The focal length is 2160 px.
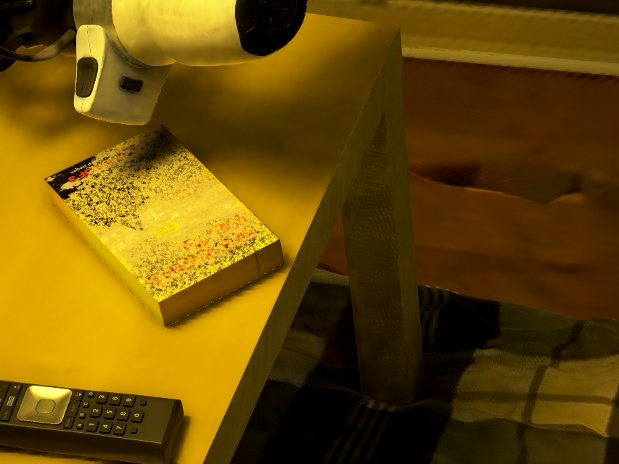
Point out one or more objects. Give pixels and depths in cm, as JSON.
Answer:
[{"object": "book", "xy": [194, 224], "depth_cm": 164.4}]

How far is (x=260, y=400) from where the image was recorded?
2.047 meters

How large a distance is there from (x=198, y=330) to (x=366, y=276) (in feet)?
1.359

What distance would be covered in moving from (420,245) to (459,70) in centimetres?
39.9

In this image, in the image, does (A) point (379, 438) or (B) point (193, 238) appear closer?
(B) point (193, 238)

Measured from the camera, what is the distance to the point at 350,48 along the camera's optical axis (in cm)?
182.0

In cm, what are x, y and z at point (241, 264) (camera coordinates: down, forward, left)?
(2.5, 161.7, 5.1)

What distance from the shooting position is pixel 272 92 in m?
1.789

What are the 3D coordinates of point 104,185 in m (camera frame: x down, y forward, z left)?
(-0.036, 1.684, 0.160)

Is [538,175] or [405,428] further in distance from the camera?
[538,175]

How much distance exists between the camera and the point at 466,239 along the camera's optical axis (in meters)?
3.171

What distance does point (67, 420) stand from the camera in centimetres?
151.9

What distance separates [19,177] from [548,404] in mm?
587

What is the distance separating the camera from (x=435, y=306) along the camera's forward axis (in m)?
2.199

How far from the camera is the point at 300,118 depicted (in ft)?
5.784

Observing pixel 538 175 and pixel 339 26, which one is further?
pixel 538 175

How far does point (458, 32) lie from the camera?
135.08 inches

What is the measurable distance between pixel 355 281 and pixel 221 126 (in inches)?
11.73
